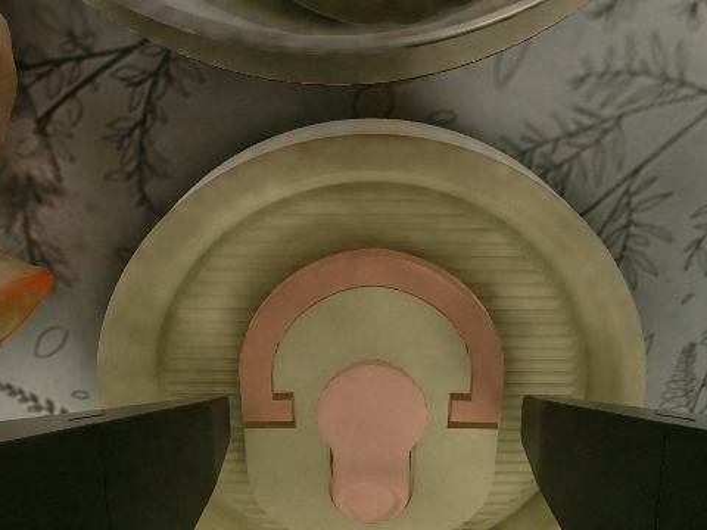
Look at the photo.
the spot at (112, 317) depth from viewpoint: 0.123 metres
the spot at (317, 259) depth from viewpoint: 0.126 metres
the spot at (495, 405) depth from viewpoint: 0.130 metres
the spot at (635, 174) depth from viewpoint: 0.132 metres
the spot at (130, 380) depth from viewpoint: 0.129 metres
